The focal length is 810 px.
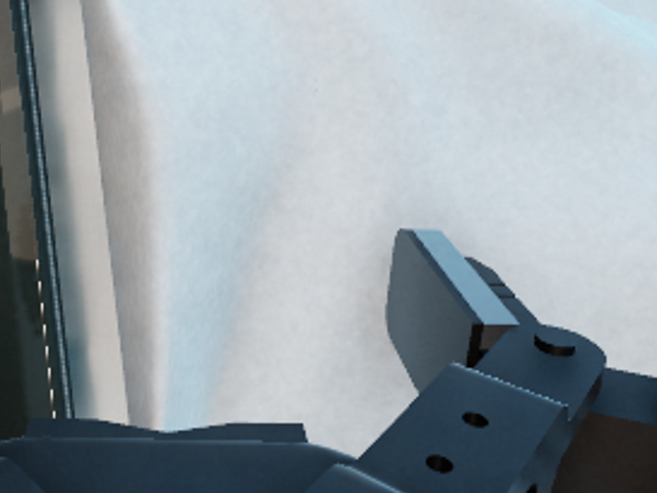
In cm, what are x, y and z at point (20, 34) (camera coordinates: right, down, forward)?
(-7.5, -5.1, 18.3)

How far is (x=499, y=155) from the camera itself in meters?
0.176

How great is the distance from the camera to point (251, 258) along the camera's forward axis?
0.166 m

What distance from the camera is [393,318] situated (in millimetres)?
157

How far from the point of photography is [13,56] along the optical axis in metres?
0.182

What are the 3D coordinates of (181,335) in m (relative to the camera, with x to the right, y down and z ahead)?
(-0.027, 0.016, 0.145)

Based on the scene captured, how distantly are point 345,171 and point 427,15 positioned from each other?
0.037 metres

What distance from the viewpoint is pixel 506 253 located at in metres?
0.175

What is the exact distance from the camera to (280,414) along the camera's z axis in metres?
0.172

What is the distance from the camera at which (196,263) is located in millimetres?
147

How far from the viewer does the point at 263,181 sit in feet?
0.535

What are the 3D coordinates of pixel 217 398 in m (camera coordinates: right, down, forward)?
(-0.024, 0.031, 0.171)

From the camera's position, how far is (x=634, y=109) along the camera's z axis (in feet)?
0.598
